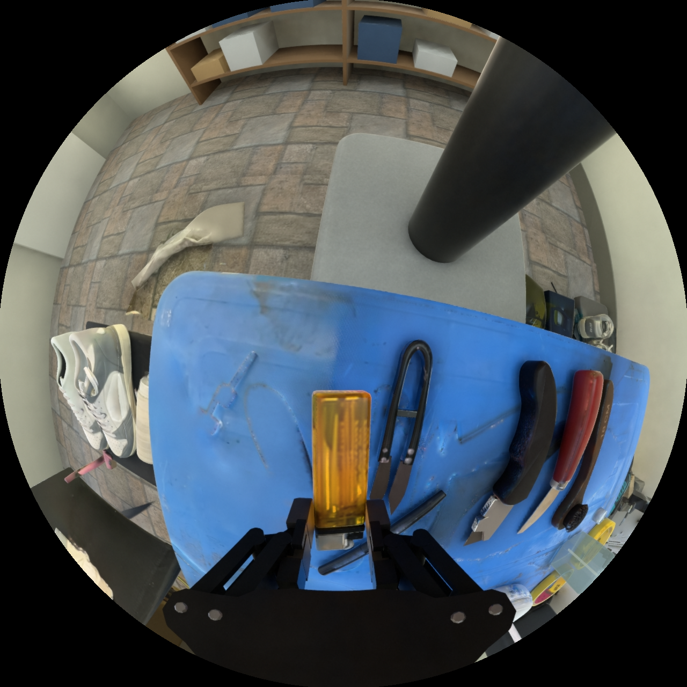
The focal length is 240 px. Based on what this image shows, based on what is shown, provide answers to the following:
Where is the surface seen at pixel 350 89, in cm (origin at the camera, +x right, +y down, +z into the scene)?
(3.8, -131.7, 72.4)

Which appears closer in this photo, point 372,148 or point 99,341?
point 99,341

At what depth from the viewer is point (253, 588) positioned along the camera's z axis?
0.038 metres

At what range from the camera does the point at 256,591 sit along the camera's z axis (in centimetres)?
3.6

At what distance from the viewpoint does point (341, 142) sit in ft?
1.398

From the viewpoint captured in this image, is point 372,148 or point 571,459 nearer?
point 571,459

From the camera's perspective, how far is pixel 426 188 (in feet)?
0.960

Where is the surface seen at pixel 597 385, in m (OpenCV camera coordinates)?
(0.209, 0.035, 0.112)

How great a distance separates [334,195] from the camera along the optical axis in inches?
16.60

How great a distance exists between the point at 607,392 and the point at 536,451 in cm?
12.6

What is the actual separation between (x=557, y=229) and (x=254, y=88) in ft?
5.892

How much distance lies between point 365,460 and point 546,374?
13.7 centimetres

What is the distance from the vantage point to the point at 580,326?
60.4cm

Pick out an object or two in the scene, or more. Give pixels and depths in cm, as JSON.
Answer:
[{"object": "black pen", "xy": [421, 512], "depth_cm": 13.2}, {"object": "sneaker", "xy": [103, 394], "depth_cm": 25.9}, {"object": "black thread snipper", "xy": [396, 491], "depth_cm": 13.4}, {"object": "yellow lighter", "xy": [348, 462], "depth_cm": 8.8}, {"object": "dark wooden shoe brush", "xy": [601, 420], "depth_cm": 12.5}, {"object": "red handled knife", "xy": [586, 394], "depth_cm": 11.8}]

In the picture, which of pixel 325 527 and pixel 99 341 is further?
pixel 99 341

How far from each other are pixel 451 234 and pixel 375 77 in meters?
1.410

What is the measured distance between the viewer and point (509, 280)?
415mm

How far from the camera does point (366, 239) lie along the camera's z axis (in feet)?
1.377
